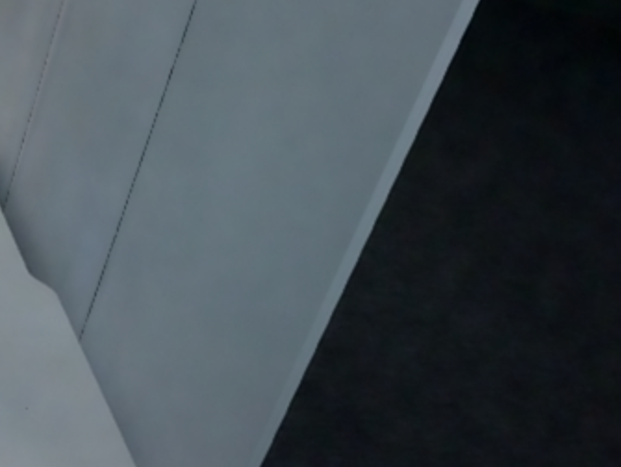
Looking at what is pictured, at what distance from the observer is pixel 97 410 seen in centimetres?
124.3

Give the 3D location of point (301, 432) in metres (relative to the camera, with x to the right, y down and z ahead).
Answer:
(-0.027, 0.525, 2.610)

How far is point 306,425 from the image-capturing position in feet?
8.68

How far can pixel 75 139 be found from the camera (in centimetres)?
139.6

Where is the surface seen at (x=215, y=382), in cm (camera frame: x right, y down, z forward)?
(-10.2, 16.0, 104.8)

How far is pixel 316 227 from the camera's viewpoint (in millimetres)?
916

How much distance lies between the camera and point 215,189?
1.07m

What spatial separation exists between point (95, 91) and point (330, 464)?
1.49 m

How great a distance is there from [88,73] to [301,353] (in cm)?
64.1

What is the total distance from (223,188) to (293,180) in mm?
132

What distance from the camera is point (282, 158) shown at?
37.96 inches

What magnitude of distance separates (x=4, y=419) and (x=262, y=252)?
42.2 cm

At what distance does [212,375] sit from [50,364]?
33.0 cm

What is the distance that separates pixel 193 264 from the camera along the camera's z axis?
109.8cm

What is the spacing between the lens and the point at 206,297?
1072 mm

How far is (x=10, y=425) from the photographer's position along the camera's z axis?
1159 mm

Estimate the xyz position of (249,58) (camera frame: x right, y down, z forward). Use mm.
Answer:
(-65, -188, 1022)

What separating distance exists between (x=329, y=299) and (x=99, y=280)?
50.0 cm
